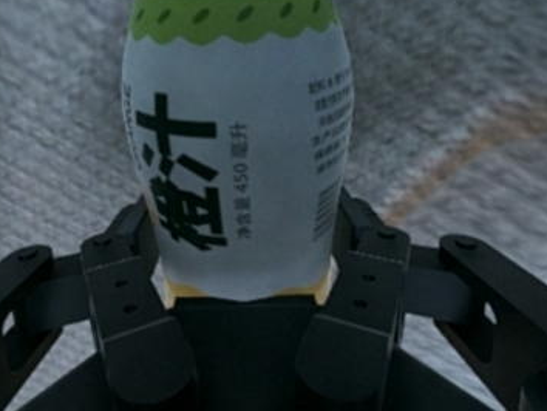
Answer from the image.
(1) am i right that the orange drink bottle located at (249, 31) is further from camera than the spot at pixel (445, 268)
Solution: No
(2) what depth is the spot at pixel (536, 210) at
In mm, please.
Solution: 212 mm
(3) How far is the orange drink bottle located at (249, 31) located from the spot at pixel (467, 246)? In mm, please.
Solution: 76 mm
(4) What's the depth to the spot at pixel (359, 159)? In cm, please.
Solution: 18.9 cm
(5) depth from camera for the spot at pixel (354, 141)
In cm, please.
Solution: 18.4 cm
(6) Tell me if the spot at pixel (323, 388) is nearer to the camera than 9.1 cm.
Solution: Yes
